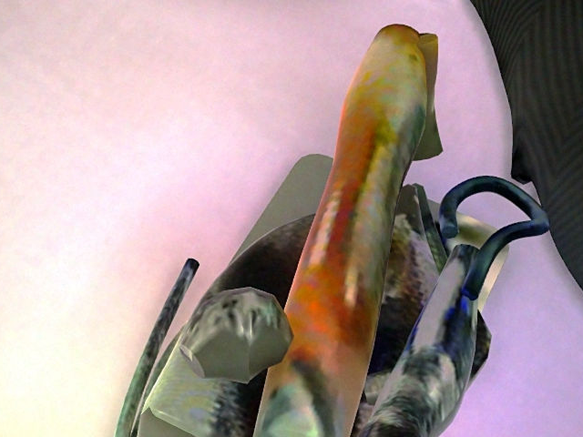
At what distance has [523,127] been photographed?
2.028 ft

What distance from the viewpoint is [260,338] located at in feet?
1.290

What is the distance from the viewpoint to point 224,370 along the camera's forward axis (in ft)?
1.301

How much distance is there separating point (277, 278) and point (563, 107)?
0.682ft

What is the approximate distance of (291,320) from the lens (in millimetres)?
416

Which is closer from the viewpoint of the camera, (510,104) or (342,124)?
(342,124)

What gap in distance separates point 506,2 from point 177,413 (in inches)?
13.05

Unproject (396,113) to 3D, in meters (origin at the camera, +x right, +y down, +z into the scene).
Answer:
(0.041, -0.041, 0.483)

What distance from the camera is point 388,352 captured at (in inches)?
18.87

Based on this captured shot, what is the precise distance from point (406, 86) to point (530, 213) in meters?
0.078

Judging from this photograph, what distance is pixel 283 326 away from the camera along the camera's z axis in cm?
40.1

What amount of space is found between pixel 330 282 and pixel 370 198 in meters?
0.045

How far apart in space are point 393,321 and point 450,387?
0.047 m

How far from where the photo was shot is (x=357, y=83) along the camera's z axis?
0.500 meters

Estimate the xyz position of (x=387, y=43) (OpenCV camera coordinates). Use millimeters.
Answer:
(40, -74, 515)

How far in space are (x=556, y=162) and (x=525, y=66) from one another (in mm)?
61

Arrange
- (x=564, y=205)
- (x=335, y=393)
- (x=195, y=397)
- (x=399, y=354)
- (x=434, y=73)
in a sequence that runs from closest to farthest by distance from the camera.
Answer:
(x=335, y=393), (x=195, y=397), (x=399, y=354), (x=434, y=73), (x=564, y=205)

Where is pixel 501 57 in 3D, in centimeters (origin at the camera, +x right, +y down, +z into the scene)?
(11.0, -8.4, 64.2)

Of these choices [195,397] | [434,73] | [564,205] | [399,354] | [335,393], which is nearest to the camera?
[335,393]

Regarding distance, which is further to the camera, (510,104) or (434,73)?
(510,104)

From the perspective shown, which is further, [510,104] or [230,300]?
[510,104]

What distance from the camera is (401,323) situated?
49.4 centimetres

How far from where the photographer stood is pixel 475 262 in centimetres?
49.0
